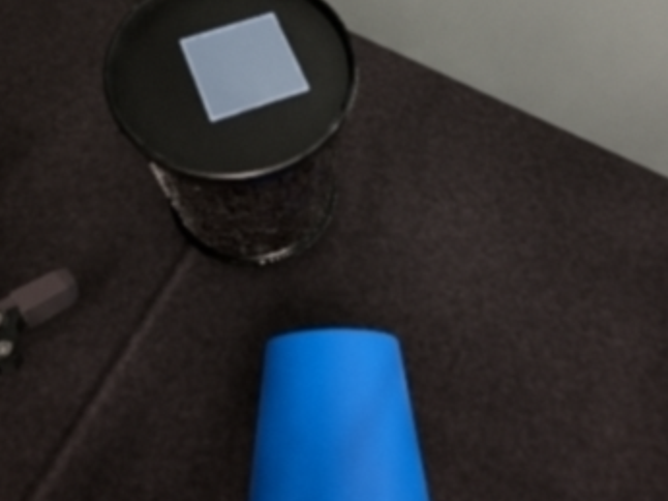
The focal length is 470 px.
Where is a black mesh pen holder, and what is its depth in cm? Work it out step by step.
Position in the image: (241, 93)
Edges: (151, 167), (354, 46)
Apparent size = √((354 - 151)² + (167 - 46)²) = 236 px
True size ≈ 8.0 cm
Depth = focal length · true size / apparent size = 470 · 8.0 / 236 = 15.9 cm
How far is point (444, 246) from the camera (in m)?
0.243
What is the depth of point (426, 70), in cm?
28.0
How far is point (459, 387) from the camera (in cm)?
22.0
